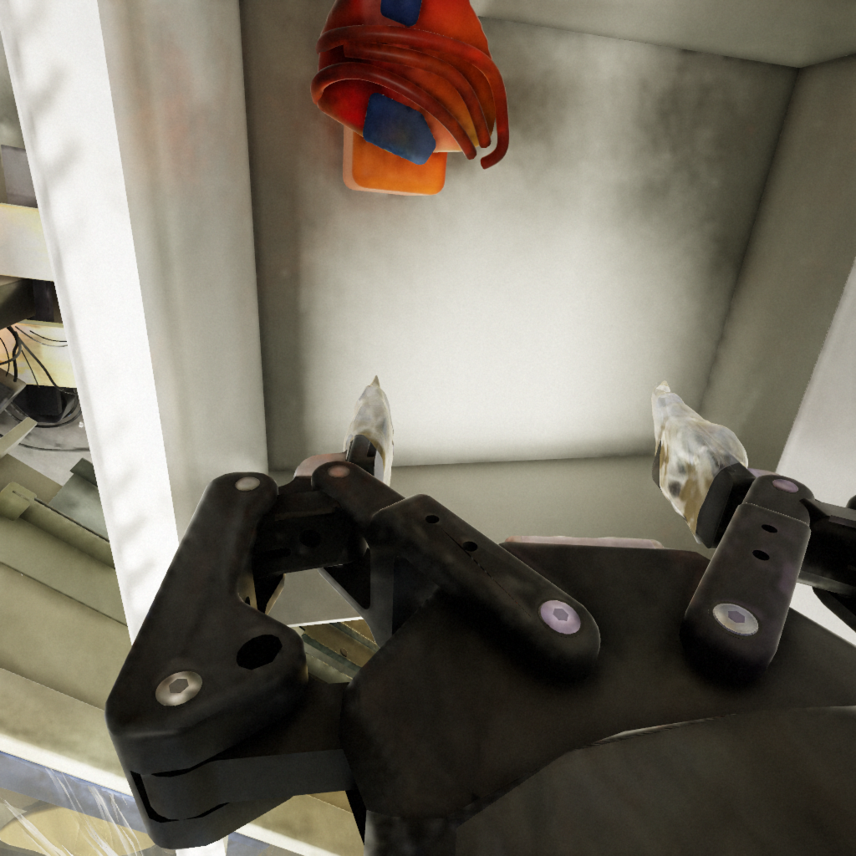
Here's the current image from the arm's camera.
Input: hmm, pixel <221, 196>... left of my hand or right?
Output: left
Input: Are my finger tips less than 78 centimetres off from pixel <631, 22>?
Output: yes
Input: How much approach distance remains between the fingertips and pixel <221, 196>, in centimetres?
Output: 8.4 centimetres
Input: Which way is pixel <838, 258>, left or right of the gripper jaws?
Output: right
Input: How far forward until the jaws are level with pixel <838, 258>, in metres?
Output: 0.229 metres
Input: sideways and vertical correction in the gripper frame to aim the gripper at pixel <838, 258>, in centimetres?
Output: right by 28.1 centimetres, then up by 1.4 centimetres
